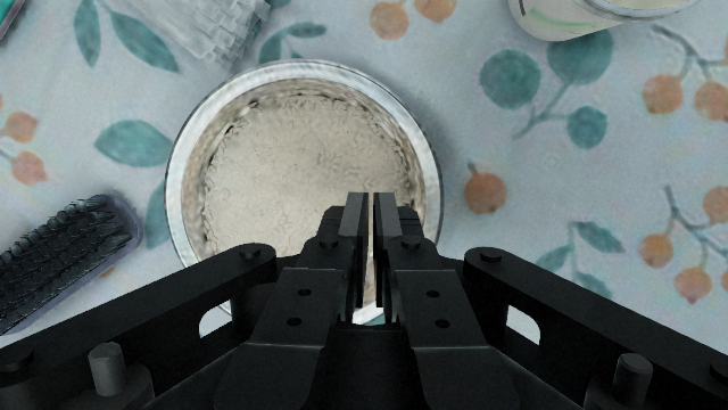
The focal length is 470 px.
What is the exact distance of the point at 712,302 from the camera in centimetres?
26.5

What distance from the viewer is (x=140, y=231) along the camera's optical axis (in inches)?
10.39

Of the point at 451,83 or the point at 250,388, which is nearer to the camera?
the point at 250,388

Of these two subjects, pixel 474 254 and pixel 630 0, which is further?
pixel 630 0

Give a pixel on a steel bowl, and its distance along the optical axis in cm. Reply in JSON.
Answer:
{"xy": [228, 103], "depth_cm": 22.2}

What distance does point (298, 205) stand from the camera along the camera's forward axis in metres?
0.241

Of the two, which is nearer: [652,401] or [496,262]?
[652,401]

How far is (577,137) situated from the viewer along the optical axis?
0.256m

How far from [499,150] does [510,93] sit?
0.101 feet

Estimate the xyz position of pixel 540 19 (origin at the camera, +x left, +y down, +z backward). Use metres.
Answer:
(-0.082, -0.086, -0.219)

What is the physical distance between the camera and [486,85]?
0.254m

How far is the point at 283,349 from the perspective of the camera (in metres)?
0.068

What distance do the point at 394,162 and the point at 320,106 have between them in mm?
46

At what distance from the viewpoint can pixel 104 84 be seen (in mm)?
259

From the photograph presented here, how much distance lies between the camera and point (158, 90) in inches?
10.20

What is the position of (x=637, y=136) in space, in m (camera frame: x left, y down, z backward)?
(-0.148, -0.037, -0.255)

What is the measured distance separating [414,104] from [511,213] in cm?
8.1

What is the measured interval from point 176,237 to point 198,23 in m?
0.102

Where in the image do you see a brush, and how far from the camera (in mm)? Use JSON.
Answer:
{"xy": [48, 265], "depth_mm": 242}
